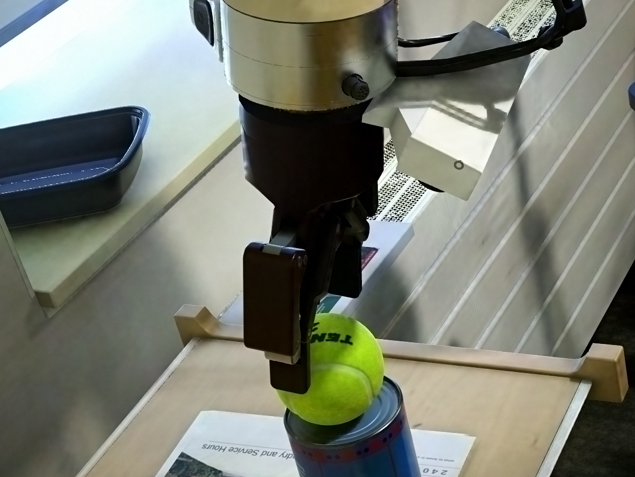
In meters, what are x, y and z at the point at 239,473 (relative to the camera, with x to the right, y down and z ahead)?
(-0.056, 0.168, 0.946)

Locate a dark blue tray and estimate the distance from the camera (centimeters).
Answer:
(37, 189), 114.7 centimeters

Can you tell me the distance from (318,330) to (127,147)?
55.5cm

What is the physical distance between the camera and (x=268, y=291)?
2.165ft

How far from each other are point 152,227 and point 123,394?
15.4cm

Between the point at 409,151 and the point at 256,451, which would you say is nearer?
the point at 409,151

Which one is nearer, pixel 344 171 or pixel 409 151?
pixel 409 151

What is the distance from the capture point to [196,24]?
705mm

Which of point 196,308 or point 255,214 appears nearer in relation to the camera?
point 196,308

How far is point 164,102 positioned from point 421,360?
0.48 m

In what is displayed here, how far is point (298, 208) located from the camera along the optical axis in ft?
2.20

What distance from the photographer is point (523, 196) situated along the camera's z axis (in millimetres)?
1624

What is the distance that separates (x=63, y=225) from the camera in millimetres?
1176

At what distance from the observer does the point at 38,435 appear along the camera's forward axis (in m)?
1.10

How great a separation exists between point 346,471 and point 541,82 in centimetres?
96.9

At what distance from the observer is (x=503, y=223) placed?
1579 millimetres

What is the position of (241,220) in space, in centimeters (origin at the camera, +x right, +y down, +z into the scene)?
(-7.7, -1.8, 133.4)

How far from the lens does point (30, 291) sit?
1084 millimetres
